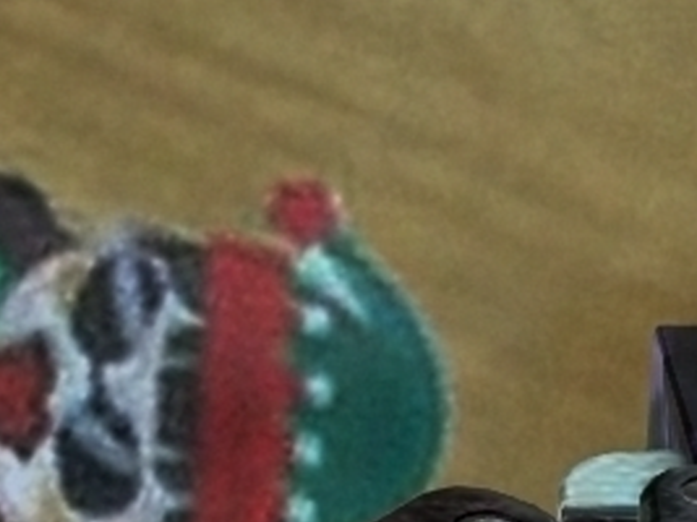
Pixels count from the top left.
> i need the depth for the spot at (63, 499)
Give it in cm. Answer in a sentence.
Along the camera's viewing axis, the spot at (63, 499) is 25.5 cm out.
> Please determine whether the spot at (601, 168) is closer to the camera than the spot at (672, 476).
No.
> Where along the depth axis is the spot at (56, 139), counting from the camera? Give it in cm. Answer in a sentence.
The distance from the camera to the spot at (56, 139) comes out to 26.1 cm.
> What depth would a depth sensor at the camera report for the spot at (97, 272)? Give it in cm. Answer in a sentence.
In this image, the depth of the spot at (97, 272) is roughly 25.9 cm.
